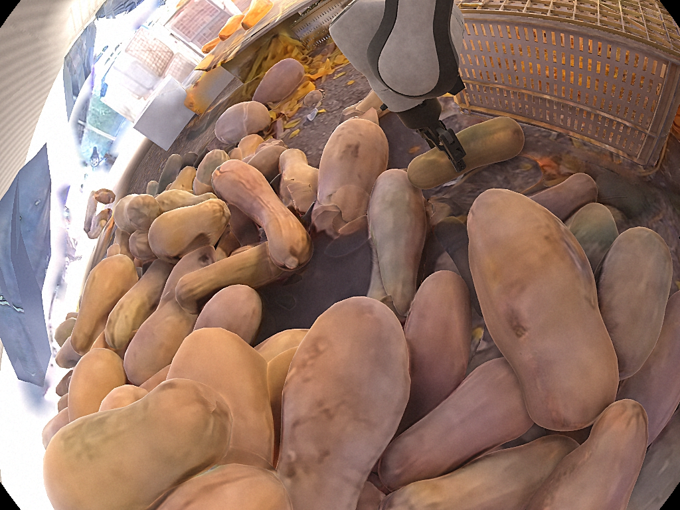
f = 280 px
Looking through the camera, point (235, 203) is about 72 cm away.
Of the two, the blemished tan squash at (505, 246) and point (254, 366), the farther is point (254, 366).
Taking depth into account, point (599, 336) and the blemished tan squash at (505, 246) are 15 cm apart.
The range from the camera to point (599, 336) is 19 cm.
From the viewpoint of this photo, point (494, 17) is 30 cm away.
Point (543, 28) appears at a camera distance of 26 cm.
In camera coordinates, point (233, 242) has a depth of 75 cm.
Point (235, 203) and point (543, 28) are 80 cm apart.
